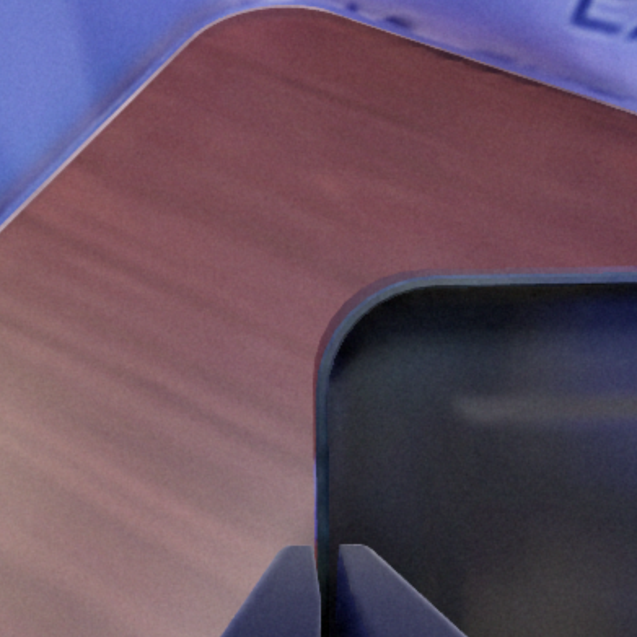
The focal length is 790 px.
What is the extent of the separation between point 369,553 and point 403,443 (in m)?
0.017

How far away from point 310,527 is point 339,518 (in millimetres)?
116

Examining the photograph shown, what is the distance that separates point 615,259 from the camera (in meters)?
0.252

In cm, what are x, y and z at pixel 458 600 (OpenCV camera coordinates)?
(1.6, 3.1, 8.9)

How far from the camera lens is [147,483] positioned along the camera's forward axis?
8.07 inches

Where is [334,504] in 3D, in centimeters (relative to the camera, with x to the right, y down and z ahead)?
(0.2, 2.0, 8.7)

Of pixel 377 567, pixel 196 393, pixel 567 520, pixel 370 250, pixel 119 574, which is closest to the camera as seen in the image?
pixel 377 567

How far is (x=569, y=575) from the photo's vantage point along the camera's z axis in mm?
89

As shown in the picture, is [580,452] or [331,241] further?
[331,241]

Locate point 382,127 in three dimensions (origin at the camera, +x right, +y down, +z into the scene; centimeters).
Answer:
(2.2, -6.8, 28.4)

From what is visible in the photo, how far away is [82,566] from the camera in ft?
0.631

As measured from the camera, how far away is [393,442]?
0.285 ft

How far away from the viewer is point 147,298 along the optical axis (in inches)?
9.41

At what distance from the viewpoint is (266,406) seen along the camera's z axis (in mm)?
219

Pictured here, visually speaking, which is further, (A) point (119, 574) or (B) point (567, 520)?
(A) point (119, 574)

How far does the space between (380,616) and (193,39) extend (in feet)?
0.958

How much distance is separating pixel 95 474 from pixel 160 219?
0.295 feet

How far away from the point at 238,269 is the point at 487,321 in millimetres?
167

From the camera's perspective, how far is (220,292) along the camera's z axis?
0.241 m

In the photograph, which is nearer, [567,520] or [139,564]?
[567,520]

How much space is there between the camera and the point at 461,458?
0.285 ft

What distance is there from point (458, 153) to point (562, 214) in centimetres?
4.1

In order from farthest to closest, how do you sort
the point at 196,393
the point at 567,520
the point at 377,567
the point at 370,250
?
the point at 370,250, the point at 196,393, the point at 567,520, the point at 377,567
